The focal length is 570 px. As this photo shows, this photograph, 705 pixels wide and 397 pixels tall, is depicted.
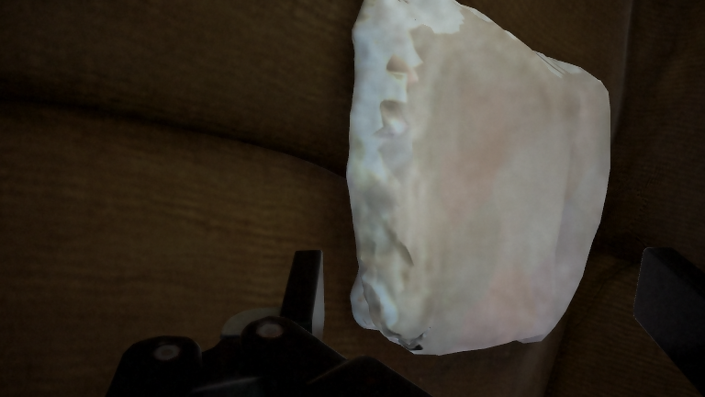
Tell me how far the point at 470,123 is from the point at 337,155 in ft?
0.191

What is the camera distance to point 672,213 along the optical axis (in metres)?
0.366

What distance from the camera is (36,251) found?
0.503 feet

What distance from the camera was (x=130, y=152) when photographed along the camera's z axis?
17.6cm

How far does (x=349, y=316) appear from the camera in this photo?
0.747ft

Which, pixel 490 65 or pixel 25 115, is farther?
pixel 490 65

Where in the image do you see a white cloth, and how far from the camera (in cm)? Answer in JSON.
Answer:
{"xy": [457, 128], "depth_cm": 19.6}

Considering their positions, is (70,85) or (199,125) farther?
(199,125)

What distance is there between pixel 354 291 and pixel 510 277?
2.54 inches

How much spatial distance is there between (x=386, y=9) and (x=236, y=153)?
0.235 ft

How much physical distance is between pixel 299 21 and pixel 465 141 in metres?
0.071

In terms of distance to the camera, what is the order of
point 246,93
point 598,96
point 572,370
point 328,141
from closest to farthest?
1. point 246,93
2. point 328,141
3. point 598,96
4. point 572,370

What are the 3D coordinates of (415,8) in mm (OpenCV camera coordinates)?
(22, -67, 201)

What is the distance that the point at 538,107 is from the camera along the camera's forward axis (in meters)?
0.238

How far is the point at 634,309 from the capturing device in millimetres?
157

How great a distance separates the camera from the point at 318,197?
0.221 m

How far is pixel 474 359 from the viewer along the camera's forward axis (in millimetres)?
289

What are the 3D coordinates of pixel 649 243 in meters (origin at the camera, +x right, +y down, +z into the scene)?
(0.198, 0.030, 0.382)
